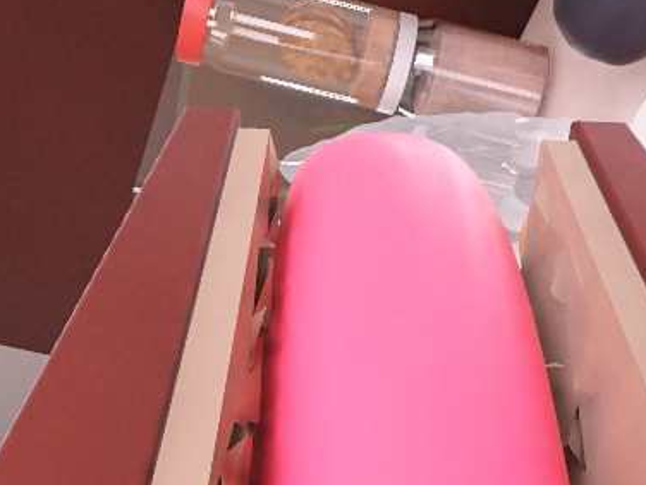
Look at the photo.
Input: Does the camera see the surface at (7, 28) at a greater distance than the tall jar near (322, 54)?
Output: yes
Input: Tell me if the surface at (528, 270) is nearer to the camera than 20 centimetres.
Output: yes
Input: Tell me: the surface at (399, 169) or the surface at (401, 475), which is nearer the camera?
Output: the surface at (401, 475)
Input: What depth does the camera see the surface at (40, 200) at? A rough figure will do. Don't use digits.
Output: one hundred forty-five centimetres
Input: Compute the depth of the surface at (155, 86) in camera coordinates. A rough figure will do. Don't use digits.
Output: one hundred twenty-three centimetres
Input: Estimate the camera's range to the surface at (244, 131). A rough figure will do. Don't use digits.
Output: seven centimetres
Input: Work out how far the surface at (40, 200) is from the surface at (528, 270). A rough figure will do. Don't use digits.
Output: one hundred forty-four centimetres
